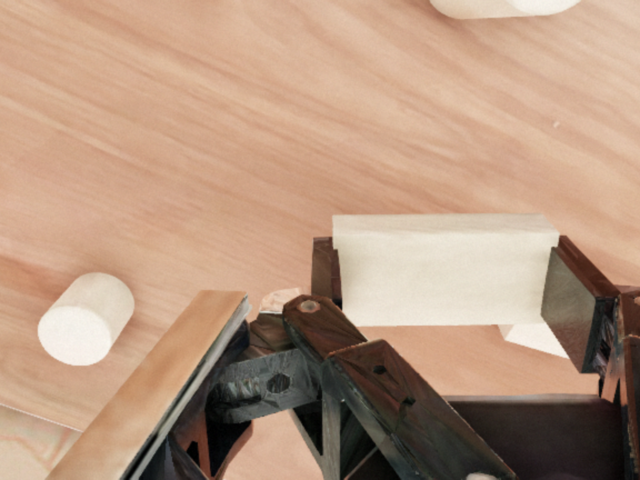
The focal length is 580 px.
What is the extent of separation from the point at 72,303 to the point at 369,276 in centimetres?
13.5

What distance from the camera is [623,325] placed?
11.2cm

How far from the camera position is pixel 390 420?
0.08 metres

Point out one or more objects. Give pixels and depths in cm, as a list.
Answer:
- short wooden cylinder (79,327): 23.3 cm
- wooden block (496,247): 15.3 cm

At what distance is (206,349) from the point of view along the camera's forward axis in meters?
0.10

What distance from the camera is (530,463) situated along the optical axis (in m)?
0.08

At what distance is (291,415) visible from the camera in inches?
4.99

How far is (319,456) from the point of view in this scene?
113mm

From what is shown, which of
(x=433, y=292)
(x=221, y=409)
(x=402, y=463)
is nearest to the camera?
(x=402, y=463)

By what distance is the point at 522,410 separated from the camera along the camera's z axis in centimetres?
9.5

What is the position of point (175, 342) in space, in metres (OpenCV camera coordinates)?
(-0.026, 0.018, 0.103)

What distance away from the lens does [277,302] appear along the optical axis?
0.436 feet

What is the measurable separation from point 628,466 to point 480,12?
14.1cm

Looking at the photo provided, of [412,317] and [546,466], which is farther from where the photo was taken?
[412,317]

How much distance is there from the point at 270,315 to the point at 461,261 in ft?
0.19

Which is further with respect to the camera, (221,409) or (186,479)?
(221,409)

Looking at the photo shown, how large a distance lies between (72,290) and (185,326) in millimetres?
155

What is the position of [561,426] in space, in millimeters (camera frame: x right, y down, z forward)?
(38, 30, 91)
